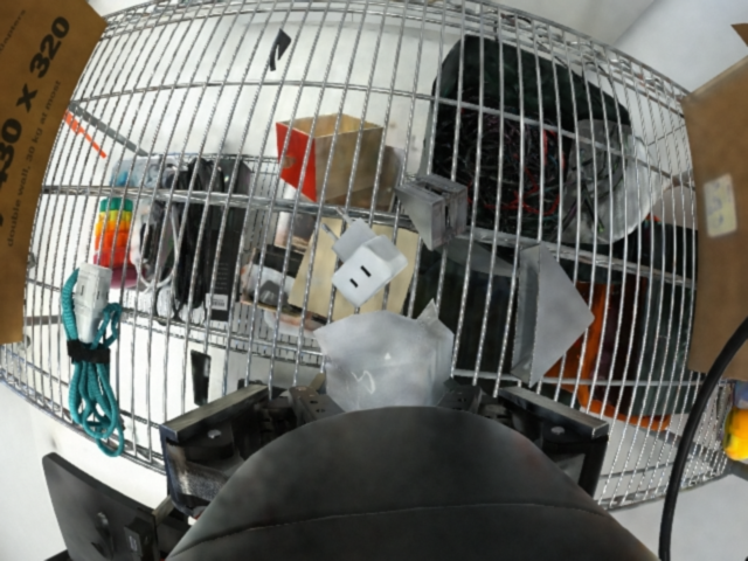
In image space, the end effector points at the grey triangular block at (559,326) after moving up.
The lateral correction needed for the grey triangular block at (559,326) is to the right.
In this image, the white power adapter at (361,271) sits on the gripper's left.
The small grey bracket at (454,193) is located fourteen centimetres from the end effector's fingertips.
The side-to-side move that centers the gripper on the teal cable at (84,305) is twenty-five centimetres to the left.
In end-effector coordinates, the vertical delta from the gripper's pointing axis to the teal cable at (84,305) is four centimetres up.
